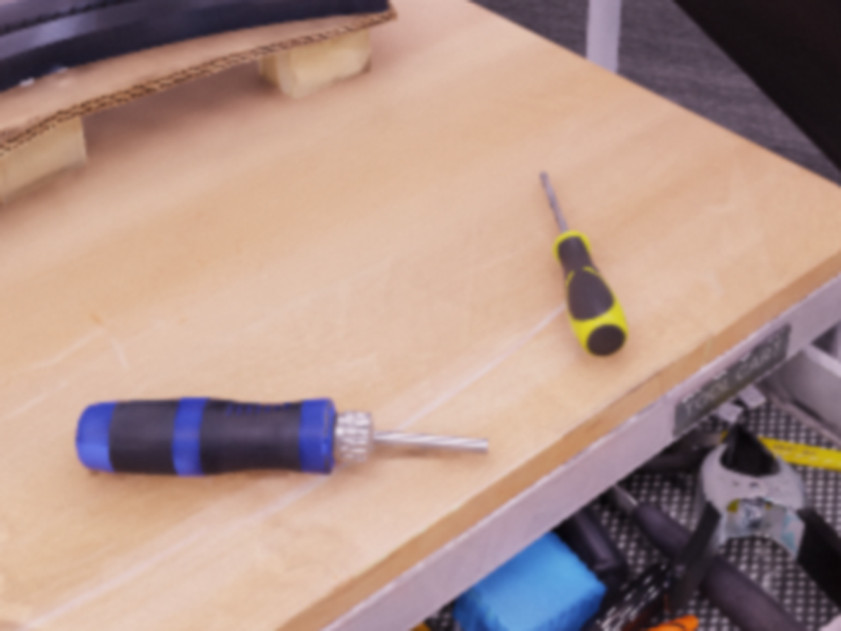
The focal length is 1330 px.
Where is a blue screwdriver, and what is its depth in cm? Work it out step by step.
Pixel: (128, 429)
Opposite edges: (75, 437), (469, 437)
Apparent size = 469 - 75 = 394 px
Physical size ≈ 17.2 cm
Distance from the camera = focal length * physical size / apparent size = 1330 * 17.2 / 394 = 58.1 cm
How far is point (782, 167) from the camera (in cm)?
78.6
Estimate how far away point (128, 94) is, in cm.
76.4
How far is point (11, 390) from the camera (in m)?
0.646
